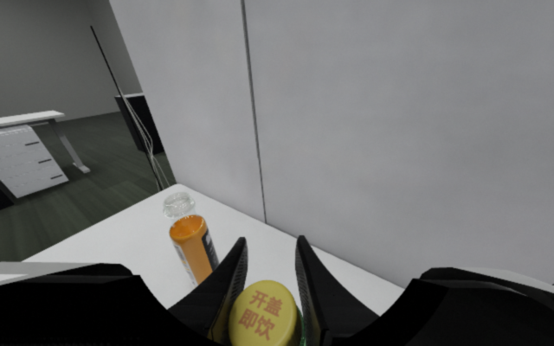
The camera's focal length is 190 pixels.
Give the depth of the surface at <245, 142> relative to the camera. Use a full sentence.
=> In camera coordinates, the surface at <245, 142> has a depth of 0.375 metres.
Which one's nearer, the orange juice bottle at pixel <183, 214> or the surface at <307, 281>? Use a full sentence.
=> Of the two, the orange juice bottle at pixel <183, 214> and the surface at <307, 281>, the one nearest the camera is the surface at <307, 281>.
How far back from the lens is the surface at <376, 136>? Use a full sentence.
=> The distance from the camera to the surface at <376, 136> comes out to 0.238 metres.
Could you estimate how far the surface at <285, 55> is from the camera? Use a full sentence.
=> The camera depth at the surface at <285, 55> is 0.258 metres.
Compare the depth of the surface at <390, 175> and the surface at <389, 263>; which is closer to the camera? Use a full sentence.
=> Measured from the camera, the closer of the surface at <390, 175> and the surface at <389, 263> is the surface at <390, 175>.
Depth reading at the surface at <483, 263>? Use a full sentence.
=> The estimated depth of the surface at <483, 263> from the camera is 0.232 metres.
